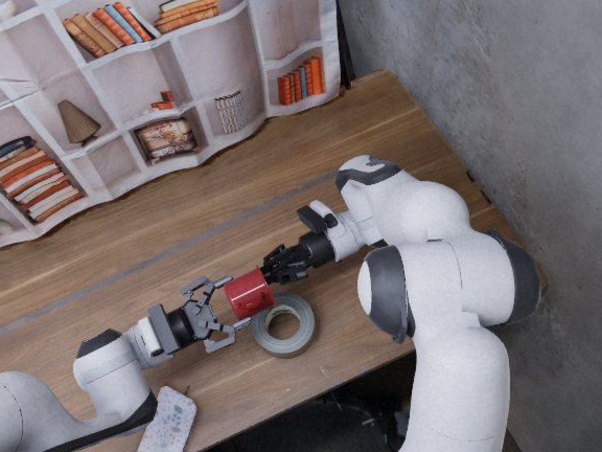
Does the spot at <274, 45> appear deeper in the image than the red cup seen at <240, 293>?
Yes

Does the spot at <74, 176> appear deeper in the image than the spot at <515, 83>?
Yes

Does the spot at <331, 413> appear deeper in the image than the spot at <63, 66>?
Yes

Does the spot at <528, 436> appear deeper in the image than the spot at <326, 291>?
Yes

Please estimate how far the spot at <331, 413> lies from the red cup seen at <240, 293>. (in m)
1.12

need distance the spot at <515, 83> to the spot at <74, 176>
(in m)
1.00

